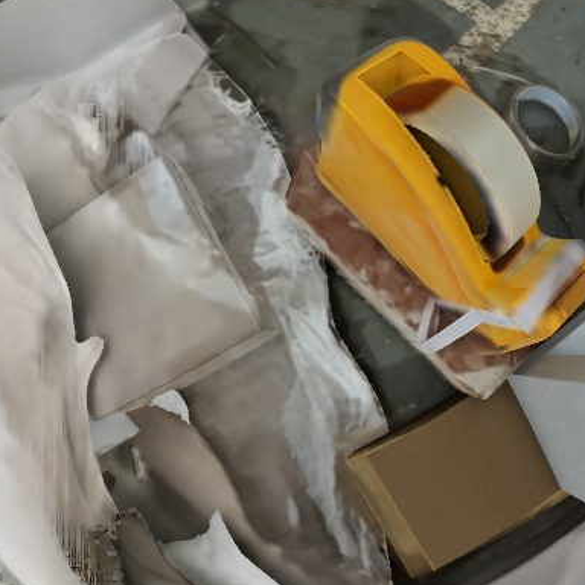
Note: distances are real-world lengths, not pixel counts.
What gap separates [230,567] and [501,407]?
0.247 m

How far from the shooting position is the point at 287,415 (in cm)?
31.7

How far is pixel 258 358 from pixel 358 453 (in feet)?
0.359

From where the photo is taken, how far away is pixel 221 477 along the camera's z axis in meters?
0.313

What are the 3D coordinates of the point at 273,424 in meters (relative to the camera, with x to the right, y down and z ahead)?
(-0.016, 0.107, 0.315)

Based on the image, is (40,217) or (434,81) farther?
(40,217)

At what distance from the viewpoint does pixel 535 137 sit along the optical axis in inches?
13.25

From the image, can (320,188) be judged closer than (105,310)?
No

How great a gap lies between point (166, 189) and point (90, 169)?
70 millimetres

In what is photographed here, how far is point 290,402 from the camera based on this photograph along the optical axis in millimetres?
317

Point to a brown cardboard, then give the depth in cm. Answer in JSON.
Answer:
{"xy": [427, 480], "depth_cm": 27.8}

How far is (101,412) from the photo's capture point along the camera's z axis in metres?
0.224

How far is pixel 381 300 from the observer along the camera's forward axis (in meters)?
0.279

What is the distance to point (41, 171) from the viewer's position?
0.246 meters

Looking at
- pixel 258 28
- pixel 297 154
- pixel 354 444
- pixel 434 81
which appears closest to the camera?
pixel 434 81

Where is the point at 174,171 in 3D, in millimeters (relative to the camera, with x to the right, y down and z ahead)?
(-75, -75, 237)

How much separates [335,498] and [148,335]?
0.217 m

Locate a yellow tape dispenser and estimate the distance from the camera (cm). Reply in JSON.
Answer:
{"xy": [395, 166], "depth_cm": 17.7}

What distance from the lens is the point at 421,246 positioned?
0.725ft
